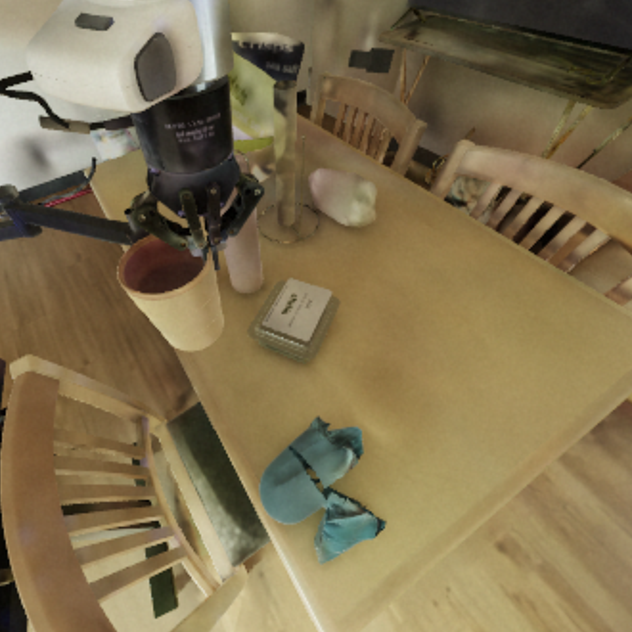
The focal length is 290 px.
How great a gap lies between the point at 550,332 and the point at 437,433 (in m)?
0.31

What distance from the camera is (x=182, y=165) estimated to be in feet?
0.71

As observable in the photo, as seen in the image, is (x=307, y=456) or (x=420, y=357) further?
(x=420, y=357)

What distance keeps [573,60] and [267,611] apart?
2.36 metres

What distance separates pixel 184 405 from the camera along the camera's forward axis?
116.0 cm

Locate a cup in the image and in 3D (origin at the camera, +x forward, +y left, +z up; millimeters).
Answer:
(186, 299), at (292, 146, 15)

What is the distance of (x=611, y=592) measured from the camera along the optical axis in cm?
101.8

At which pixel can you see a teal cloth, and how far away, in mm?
(343, 531), 333 mm

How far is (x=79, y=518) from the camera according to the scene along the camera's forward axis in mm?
325

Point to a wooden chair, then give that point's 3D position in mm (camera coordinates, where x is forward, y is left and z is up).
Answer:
[617, 207], at (709, -535, 192)

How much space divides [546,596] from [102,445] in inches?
52.56

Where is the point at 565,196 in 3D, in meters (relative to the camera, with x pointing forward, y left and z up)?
(0.756, -0.482, 0.236)

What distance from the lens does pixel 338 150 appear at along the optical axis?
98.9 cm

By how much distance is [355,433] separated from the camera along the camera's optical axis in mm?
400

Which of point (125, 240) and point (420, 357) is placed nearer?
point (125, 240)

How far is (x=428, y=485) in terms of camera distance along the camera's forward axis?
0.45 metres

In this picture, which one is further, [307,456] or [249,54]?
[249,54]

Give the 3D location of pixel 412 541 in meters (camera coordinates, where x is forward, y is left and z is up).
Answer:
(0.402, -0.115, -0.303)

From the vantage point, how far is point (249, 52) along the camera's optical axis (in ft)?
2.30

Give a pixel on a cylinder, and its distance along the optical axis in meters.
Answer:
[282, 154], 0.612 meters

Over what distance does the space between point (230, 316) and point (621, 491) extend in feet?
4.82
